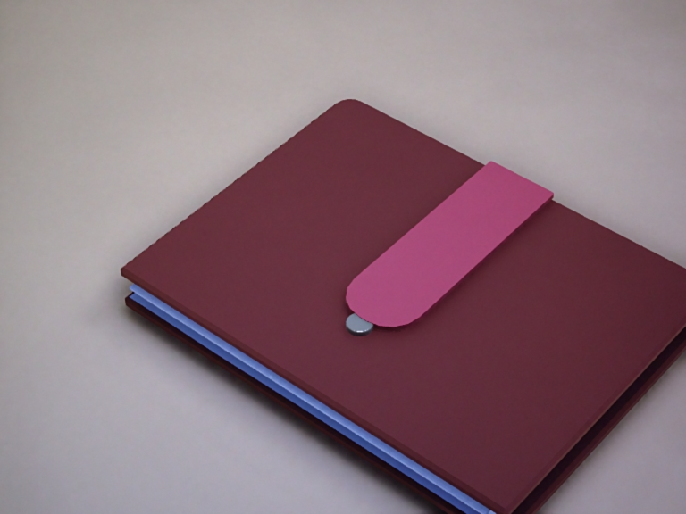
camera range to pixel (291, 74) (centimetres)	42.8
lens-to-pixel (309, 160) distance (centimetres)	38.4
more distant: the maroon rectangular slab at (474, 271) or pixel (582, 59)	pixel (582, 59)
